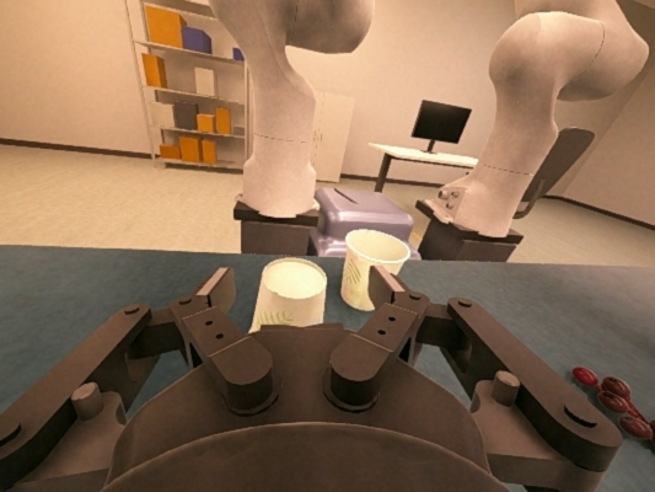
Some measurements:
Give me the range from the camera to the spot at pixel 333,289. 319 mm or so.
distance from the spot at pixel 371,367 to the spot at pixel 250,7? About 445 mm.
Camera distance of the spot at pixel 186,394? 55 mm, roughly.
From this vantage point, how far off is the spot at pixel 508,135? Looks like 501 mm.
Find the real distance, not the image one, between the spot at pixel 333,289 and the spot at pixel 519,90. ~500 mm
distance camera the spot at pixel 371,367 Around 57 mm.
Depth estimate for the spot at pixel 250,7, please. Its depth is about 305 mm.
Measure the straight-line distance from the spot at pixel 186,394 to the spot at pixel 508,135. Roughly 647 mm.
